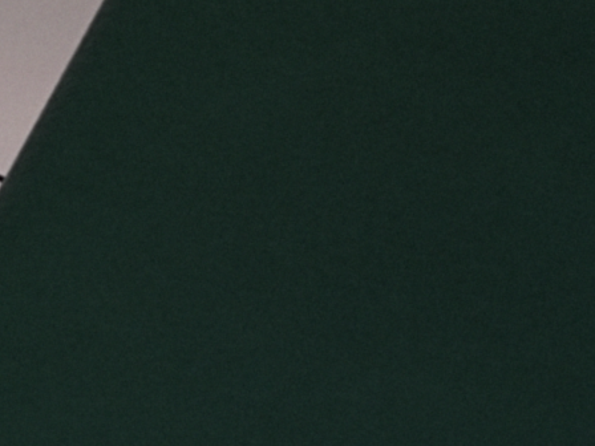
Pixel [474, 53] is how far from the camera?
42.9 cm
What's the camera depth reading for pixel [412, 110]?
42.1 cm
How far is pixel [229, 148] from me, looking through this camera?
41.3 cm
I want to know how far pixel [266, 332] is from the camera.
39.2 cm
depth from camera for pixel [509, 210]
40.9 cm
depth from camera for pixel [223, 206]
40.6 cm
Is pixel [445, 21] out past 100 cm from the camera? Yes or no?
No
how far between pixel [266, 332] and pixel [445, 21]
5.7 cm
